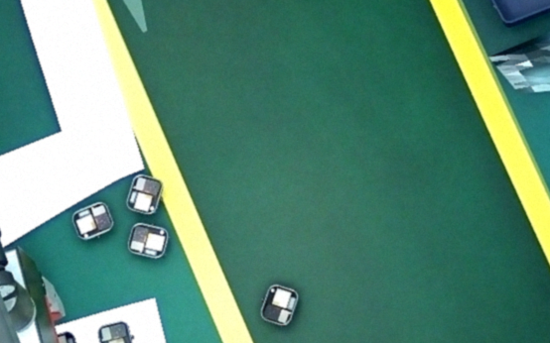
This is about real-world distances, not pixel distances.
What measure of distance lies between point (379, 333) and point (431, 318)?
62 millimetres

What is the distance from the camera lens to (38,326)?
2915mm

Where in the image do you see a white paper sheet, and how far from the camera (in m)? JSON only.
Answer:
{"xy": [113, 145], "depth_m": 3.262}

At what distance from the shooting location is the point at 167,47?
10.783 feet

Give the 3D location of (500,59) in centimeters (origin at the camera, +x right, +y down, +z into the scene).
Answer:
(26.6, -13.1, 323.5)

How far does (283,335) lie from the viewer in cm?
319.9

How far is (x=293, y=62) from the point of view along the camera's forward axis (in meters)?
3.27

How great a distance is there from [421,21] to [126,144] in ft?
1.24

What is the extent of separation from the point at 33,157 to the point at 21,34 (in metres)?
0.15

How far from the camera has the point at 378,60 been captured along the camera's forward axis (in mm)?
3257

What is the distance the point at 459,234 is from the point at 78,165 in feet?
1.50

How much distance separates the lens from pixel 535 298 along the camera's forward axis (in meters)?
3.18

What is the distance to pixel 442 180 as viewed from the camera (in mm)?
3218

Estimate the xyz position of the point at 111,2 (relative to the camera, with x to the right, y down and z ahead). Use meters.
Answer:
(-0.196, -0.203, 3.305)

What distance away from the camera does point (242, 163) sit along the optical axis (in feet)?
10.65
